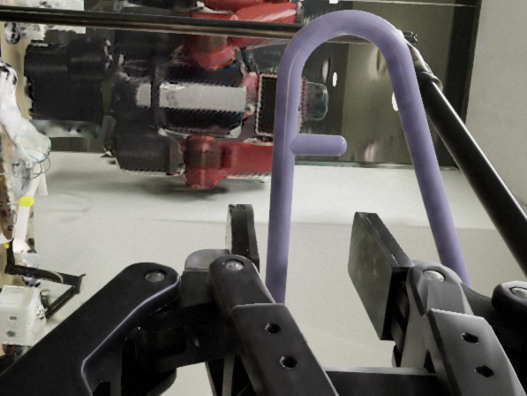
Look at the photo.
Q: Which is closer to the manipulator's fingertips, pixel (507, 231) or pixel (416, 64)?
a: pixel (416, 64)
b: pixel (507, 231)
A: b
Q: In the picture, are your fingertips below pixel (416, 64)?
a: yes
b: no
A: a
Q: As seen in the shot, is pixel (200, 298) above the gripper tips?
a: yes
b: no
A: b
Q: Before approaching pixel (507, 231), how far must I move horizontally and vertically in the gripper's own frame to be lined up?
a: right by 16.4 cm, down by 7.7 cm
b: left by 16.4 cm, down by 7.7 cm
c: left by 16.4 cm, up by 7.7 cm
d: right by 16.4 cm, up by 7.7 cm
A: a
